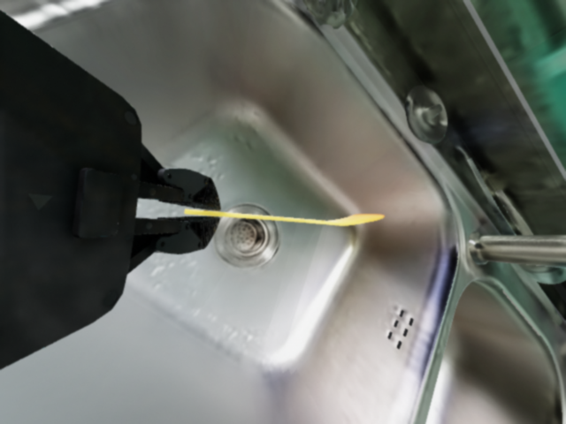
the steel tap seen at (547, 250) lateral offset relative to the gripper (inches) = 13.9 to the right
TCP vertical move in camera frame for the grey oval disc seen at (428, 107) = up
depth to the grey oval disc seen at (428, 107) (inches) = 8.7
required lateral move for the grey oval disc seen at (428, 107) = right
